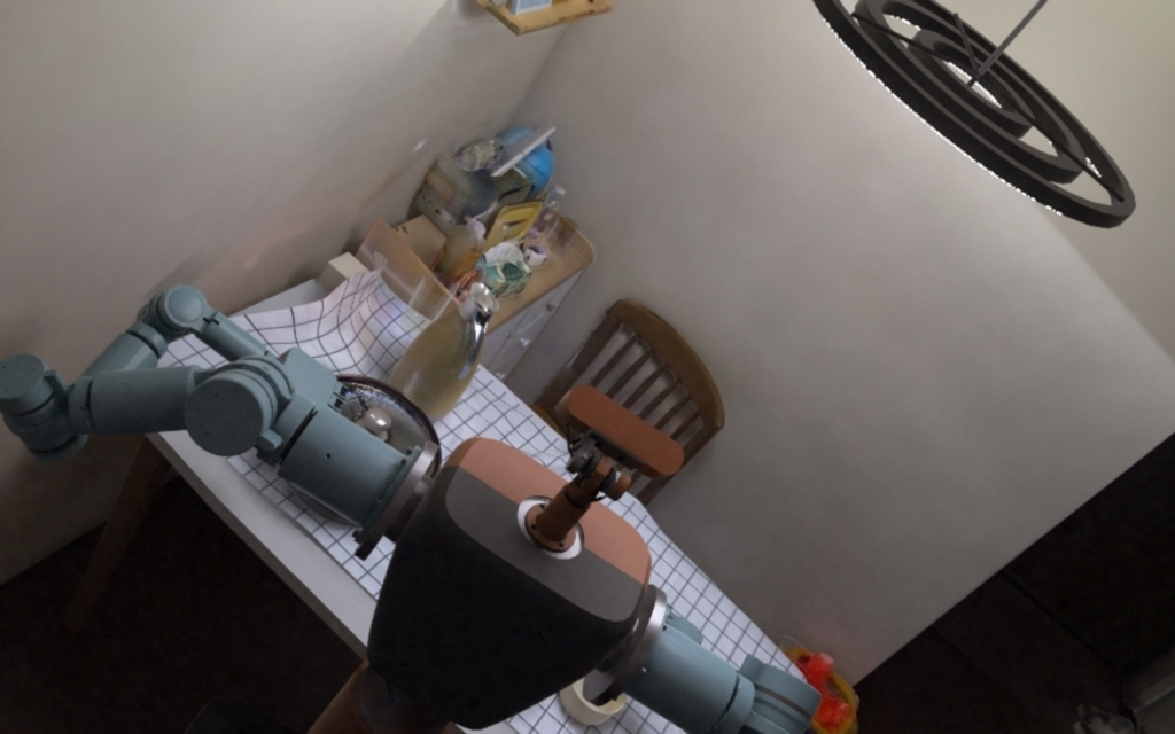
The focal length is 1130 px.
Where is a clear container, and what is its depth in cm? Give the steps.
Position in the image: (430, 291)
Edge pixels: (407, 333), (445, 276)
Size in the image = sqrt((445 - 407)**2 + (333 - 276)**2) = 69 px
Real size ~ 14.2 cm
Depth = focal length * real size / size in the image = 1130 * 14.2 / 69 = 232.6 cm
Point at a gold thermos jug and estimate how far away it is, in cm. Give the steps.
Position in the image: (427, 384)
Edge pixels: (422, 330), (477, 366)
Size in the image = sqrt((477 - 422)**2 + (366 - 330)**2) = 66 px
Real size ~ 12.4 cm
Depth = focal length * real size / size in the image = 1130 * 12.4 / 66 = 212.3 cm
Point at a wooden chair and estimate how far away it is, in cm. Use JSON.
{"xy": [672, 356], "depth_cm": 287.3}
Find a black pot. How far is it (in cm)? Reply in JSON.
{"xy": [358, 377], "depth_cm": 200.5}
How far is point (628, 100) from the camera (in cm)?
271.2
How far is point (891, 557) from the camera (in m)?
2.87
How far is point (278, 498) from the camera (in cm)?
188.7
